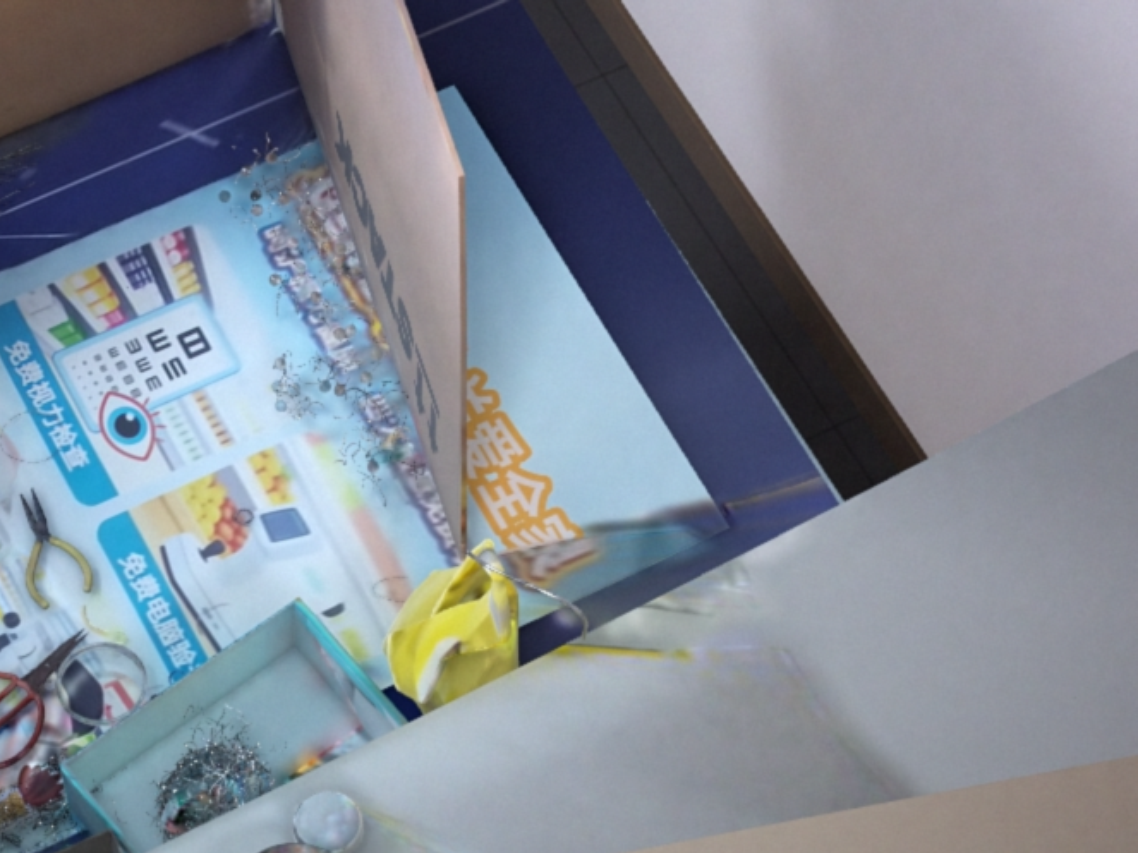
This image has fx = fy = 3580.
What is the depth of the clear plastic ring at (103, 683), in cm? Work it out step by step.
Actual span ≈ 8.8 cm
Endpoints: (55, 683), (147, 683)
Span in the image = 147 - 55 = 92 px
Distance from the camera = focal length × actual span / span in the image = 3580 × 8.8 / 92 = 342.4 cm
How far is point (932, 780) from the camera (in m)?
3.17
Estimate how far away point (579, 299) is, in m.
3.66
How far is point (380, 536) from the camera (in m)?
3.52
